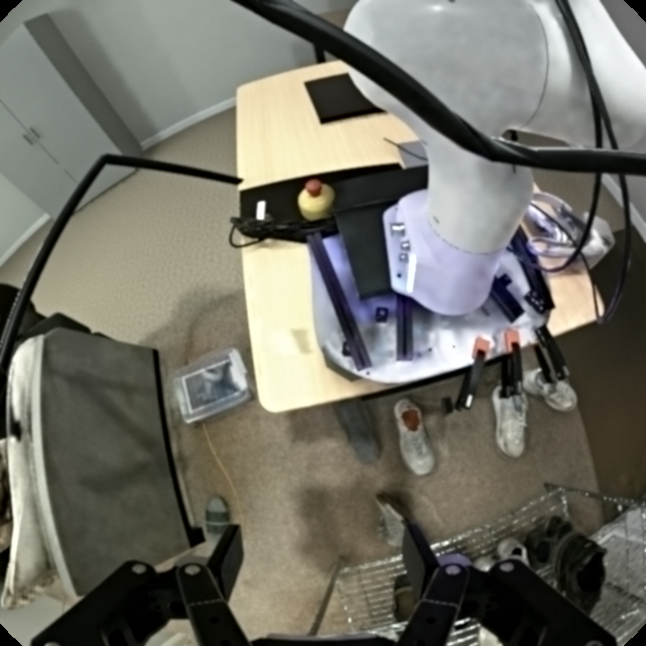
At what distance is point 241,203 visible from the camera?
640 mm

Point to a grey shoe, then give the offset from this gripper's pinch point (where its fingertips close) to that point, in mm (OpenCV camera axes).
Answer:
(417, 435), offset (322, 280, 832)

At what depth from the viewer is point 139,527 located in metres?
0.74

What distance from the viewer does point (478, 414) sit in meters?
1.05

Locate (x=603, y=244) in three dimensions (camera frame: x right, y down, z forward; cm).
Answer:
(51.7, -14.4, 37.9)

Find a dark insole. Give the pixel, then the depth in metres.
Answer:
[357, 427], 1.120 metres

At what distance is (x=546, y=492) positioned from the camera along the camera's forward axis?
2.845ft

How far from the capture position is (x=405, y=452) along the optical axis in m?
1.01

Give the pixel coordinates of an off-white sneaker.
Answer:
[506, 425]

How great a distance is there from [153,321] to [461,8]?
1733mm

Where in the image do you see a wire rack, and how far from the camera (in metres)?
[557, 487], 0.779 metres

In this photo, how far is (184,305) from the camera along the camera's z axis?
1.49 metres

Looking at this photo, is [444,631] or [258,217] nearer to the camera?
[444,631]

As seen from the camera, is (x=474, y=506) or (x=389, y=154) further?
(x=474, y=506)

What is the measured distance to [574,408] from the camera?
3.142 ft

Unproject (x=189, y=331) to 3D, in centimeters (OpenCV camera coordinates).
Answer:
(-66.9, 4.3, 142.2)

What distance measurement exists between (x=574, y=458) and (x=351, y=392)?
3.925 ft

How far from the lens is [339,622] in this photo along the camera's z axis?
32.29 inches

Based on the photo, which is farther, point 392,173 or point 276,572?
point 276,572

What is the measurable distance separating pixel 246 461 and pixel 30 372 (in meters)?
0.90

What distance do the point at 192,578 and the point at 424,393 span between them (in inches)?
45.81
